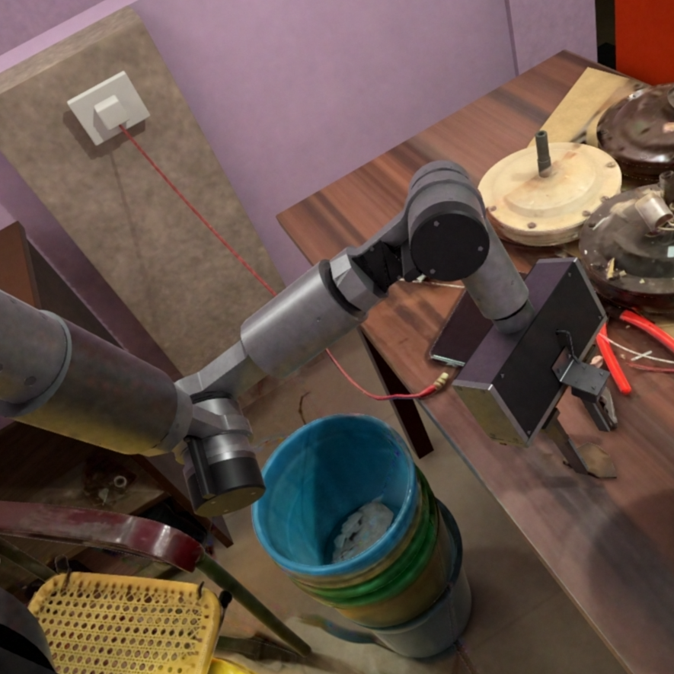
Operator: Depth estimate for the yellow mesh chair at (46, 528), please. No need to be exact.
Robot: 100 cm
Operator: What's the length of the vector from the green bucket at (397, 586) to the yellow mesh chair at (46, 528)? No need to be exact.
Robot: 53 cm
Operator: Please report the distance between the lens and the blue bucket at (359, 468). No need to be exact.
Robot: 117 cm
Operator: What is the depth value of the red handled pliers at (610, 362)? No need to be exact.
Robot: 74 cm
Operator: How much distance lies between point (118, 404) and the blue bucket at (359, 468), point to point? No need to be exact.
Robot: 79 cm
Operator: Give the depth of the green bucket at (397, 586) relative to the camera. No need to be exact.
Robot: 101 cm
